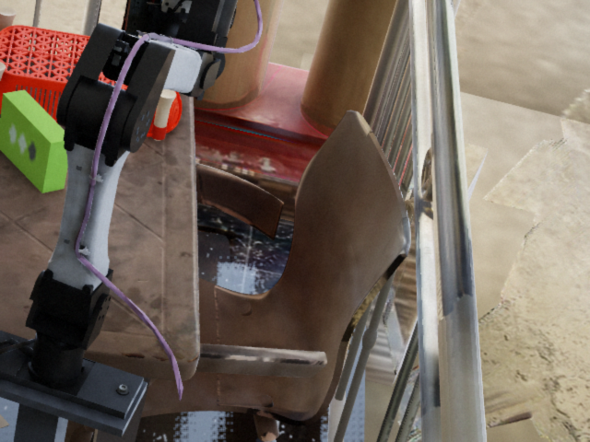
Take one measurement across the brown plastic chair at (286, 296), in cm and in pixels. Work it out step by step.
Real size: about 49.7 cm
Edge pixels: (227, 411), (373, 132)
Size in pixels = sqrt((373 - 227)^2 + (411 - 132)^2) = 315 px
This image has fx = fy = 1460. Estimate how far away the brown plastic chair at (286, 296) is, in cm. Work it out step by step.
Distance = focal length * real size / size in pixels = 1460 * 49.7 / 315 = 230.4 cm
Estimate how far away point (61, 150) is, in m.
2.119
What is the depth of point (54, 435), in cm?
182.4
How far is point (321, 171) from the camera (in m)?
2.419
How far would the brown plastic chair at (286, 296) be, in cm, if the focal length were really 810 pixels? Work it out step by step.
Distance = focal length * real size / size in pixels = 810 * 49.7 / 315 = 127.8 cm
